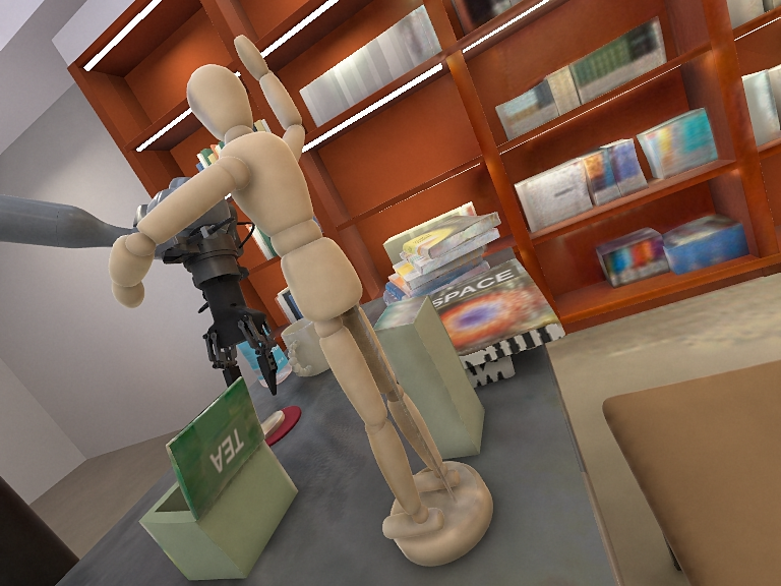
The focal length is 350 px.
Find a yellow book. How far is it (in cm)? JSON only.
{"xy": [438, 238], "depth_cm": 66.5}
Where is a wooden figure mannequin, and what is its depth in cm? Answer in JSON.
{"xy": [426, 523], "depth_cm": 22.3}
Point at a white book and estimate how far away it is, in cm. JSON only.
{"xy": [419, 261], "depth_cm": 65.8}
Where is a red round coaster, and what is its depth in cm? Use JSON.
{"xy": [288, 412], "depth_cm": 52.7}
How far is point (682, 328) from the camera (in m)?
1.404
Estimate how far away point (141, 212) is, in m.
0.731
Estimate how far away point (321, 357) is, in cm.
61.5
